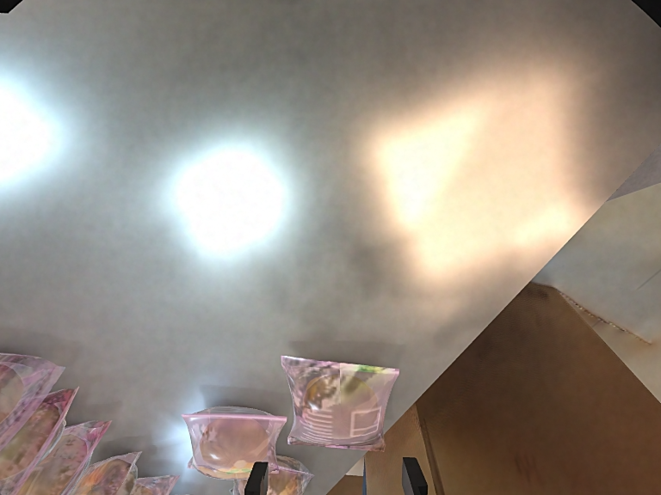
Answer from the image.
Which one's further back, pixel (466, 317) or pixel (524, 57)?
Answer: pixel (466, 317)
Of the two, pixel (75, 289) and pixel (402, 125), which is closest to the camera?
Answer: pixel (402, 125)
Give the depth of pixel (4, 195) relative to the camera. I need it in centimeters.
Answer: 16.5cm
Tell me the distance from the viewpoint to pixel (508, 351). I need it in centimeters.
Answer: 68.6cm
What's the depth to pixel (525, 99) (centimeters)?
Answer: 13.8cm
